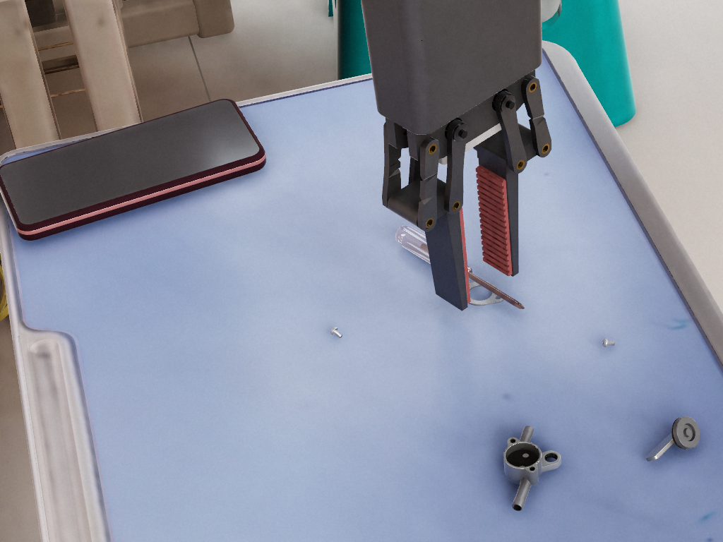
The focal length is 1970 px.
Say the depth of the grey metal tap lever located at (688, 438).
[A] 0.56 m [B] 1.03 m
[B]
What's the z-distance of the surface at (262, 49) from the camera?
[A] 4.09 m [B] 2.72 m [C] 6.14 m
[B]
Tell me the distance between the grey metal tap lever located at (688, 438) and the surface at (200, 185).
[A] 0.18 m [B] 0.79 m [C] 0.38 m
[C]
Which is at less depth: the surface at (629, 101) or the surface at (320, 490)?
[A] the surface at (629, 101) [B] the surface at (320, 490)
[B]
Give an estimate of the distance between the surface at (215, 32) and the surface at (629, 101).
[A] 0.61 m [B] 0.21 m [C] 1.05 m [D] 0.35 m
[A]
